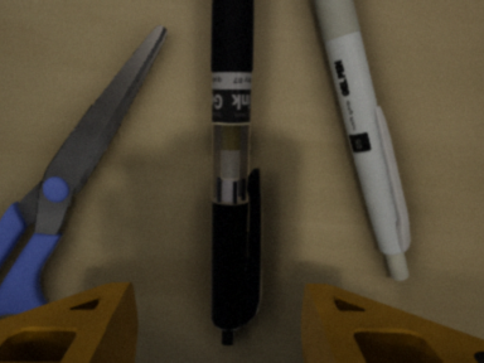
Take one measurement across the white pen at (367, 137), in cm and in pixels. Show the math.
Physical size ~ 1.2 cm
Edges: (349, 142), (389, 132)
Size in the image = sqrt((389 - 349)**2 + (142 - 132)**2) = 41 px
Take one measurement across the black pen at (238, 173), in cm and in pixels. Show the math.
Physical size ~ 1.5 cm
Edges: (211, 173), (260, 173)
Size in the image = 260 - 211 = 49 px
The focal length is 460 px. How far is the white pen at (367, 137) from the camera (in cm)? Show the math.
Distance from the camera = focal length * physical size / size in the image = 460 * 1.2 / 41 = 13.5 cm
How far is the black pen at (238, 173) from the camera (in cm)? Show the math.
Distance from the camera = focal length * physical size / size in the image = 460 * 1.5 / 49 = 14.1 cm
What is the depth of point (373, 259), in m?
0.154
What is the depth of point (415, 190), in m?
0.149
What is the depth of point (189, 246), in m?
0.156
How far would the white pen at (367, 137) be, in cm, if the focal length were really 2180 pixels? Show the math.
Distance from the camera = focal length * physical size / size in the image = 2180 * 1.2 / 41 = 63.8 cm
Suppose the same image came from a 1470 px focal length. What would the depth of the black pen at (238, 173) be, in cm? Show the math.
Distance from the camera = focal length * physical size / size in the image = 1470 * 1.5 / 49 = 45.0 cm
